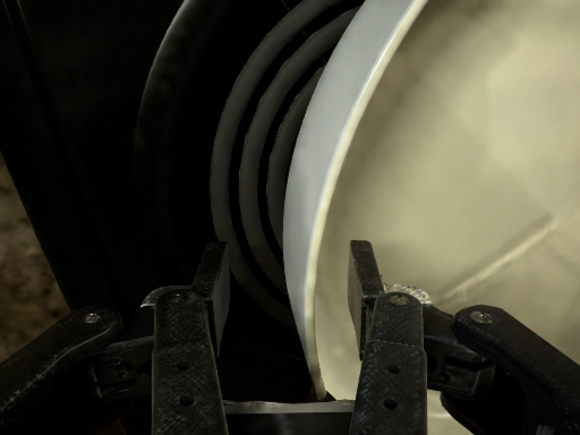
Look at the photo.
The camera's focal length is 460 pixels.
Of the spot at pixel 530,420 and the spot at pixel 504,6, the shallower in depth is the spot at pixel 530,420.
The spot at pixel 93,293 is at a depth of 7.2 inches.
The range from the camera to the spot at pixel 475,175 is 8.2 inches.
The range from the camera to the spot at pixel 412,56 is 7.0 inches.
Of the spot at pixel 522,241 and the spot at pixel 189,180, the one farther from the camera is the spot at pixel 522,241.
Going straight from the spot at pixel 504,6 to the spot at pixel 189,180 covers 5.7 inches.
